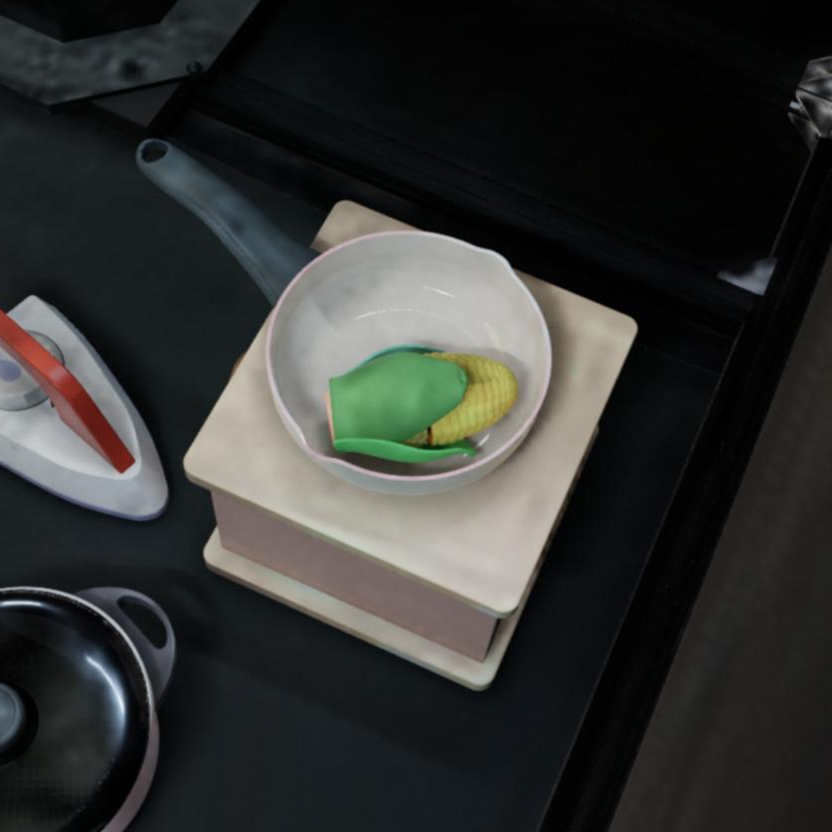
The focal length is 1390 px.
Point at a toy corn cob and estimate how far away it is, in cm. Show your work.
Pixel: (419, 400)
Edge pixels: (325, 391), (502, 416)
Size in the image = √((502 - 325)² + (416 - 391)²) = 179 px
Actual size ≈ 7.1 cm
Distance = focal length × actual size / size in the image = 1390 × 7.1 / 179 = 55.1 cm
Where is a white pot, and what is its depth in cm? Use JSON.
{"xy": [149, 654], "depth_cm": 58.6}
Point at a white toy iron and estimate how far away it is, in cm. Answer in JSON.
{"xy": [58, 383], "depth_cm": 61.6}
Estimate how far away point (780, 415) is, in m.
0.615
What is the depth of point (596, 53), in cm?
83.4
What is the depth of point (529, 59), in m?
0.827
